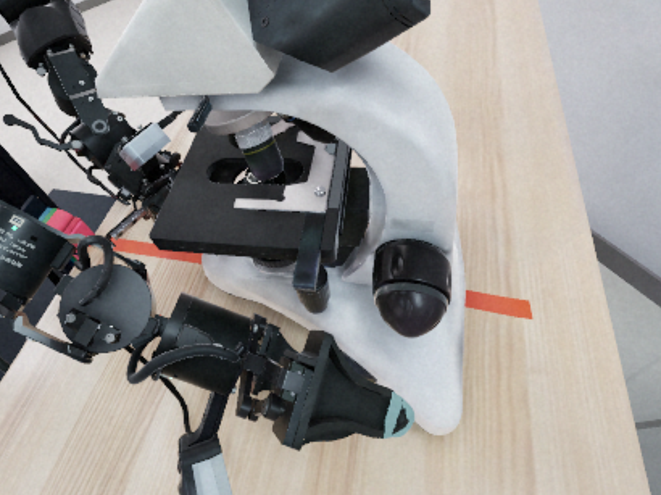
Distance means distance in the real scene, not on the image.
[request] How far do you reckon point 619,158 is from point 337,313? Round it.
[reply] My estimate is 98 centimetres.
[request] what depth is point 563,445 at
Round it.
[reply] About 37 centimetres.
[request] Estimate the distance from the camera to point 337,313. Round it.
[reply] Its depth is about 38 centimetres.
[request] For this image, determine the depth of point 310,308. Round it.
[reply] Depth: 34 centimetres.
